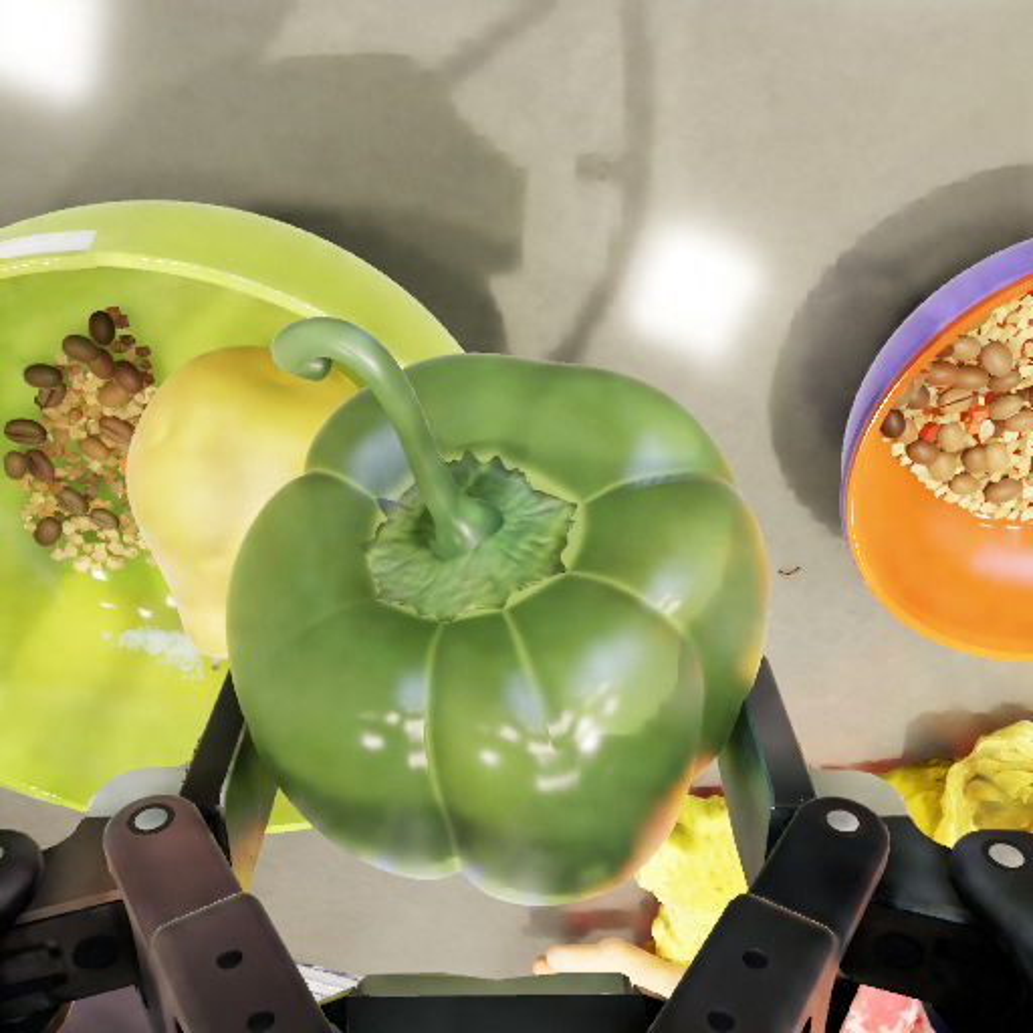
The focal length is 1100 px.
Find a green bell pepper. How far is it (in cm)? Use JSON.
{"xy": [483, 682], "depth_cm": 13.5}
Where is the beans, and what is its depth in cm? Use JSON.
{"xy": [128, 382], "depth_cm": 32.7}
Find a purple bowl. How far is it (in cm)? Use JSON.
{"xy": [931, 323], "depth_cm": 28.3}
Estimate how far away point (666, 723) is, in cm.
13.8
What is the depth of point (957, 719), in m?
0.42
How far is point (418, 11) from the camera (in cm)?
27.5
